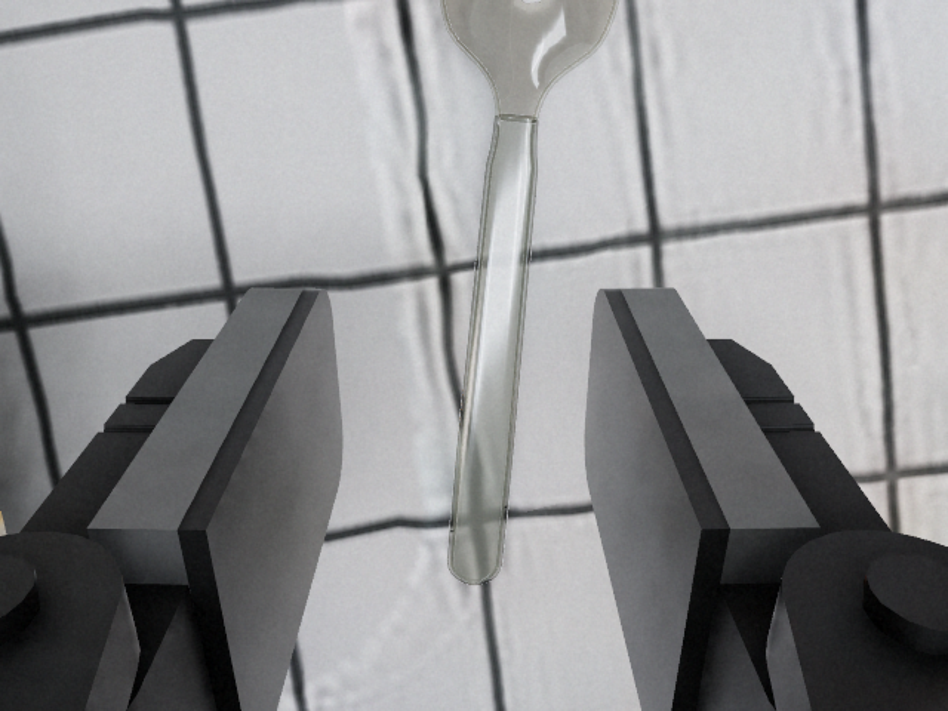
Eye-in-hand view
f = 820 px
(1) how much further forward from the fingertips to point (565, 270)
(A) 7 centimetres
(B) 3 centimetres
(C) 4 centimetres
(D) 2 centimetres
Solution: A
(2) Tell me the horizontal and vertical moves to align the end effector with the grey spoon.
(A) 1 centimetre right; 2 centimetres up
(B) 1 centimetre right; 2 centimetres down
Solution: A
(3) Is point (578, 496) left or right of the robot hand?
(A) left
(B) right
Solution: B
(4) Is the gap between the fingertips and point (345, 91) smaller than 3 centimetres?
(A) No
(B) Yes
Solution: A
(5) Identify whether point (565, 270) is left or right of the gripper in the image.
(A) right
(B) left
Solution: A
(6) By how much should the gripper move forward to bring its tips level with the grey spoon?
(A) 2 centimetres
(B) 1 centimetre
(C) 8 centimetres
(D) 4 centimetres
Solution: C
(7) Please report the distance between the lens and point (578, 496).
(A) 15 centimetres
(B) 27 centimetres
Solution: A
